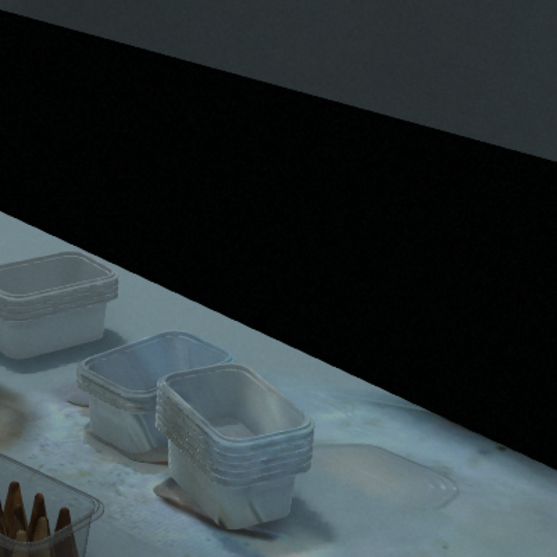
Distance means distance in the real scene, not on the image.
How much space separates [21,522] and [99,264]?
14.51 inches

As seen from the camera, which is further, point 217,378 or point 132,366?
point 132,366

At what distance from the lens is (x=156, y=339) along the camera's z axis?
106.7 centimetres

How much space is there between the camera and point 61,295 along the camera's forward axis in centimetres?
112.7

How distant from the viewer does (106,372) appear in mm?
1032

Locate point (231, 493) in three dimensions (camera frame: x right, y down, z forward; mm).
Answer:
(-31, 142, 904)

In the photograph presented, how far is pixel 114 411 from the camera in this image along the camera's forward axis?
3.272 feet

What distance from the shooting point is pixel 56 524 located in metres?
0.859

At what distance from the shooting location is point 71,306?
1.138 m

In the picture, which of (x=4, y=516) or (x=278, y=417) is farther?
(x=278, y=417)

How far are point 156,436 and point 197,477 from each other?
0.273 feet

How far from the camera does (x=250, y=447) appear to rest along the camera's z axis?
0.887m

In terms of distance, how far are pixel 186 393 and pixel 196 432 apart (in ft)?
0.228

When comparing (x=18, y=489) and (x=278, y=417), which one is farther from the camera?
(x=278, y=417)

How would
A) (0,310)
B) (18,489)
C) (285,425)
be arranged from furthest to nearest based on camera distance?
1. (0,310)
2. (285,425)
3. (18,489)

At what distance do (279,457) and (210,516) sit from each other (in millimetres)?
68

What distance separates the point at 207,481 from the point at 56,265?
34.3cm

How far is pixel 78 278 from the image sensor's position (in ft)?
3.949

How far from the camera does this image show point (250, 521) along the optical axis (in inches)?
36.21

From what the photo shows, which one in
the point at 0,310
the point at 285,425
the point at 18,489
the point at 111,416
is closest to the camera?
the point at 18,489

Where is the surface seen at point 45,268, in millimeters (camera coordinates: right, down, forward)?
(-201, -8, 1188)

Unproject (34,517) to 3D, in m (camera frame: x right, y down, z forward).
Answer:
(-0.154, 0.150, 0.866)

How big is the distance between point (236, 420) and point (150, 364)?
0.107m
